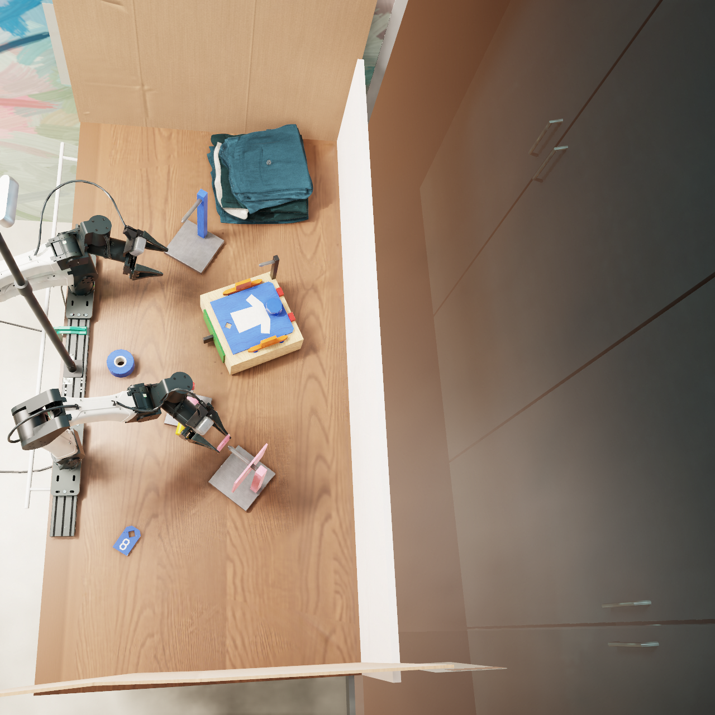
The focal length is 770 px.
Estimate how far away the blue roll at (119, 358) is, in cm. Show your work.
Actual span ≈ 7.8 cm
Opposite edges: (117, 349), (123, 377)
Span in the image = sqrt((123 - 117)^2 + (377 - 349)^2) = 29 px
Distance = focal length * actual span / span in the image = 770 * 7.8 / 29 = 207.1 cm
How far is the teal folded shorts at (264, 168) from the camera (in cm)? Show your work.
Actual span ≈ 24.7 cm
Opposite edges: (228, 178), (306, 157)
Span in the image = sqrt((306 - 228)^2 + (178 - 157)^2) = 81 px
Distance = focal length * actual span / span in the image = 770 * 24.7 / 81 = 234.8 cm
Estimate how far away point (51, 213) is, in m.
3.008
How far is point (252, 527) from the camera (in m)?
2.095
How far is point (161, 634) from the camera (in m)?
1.964
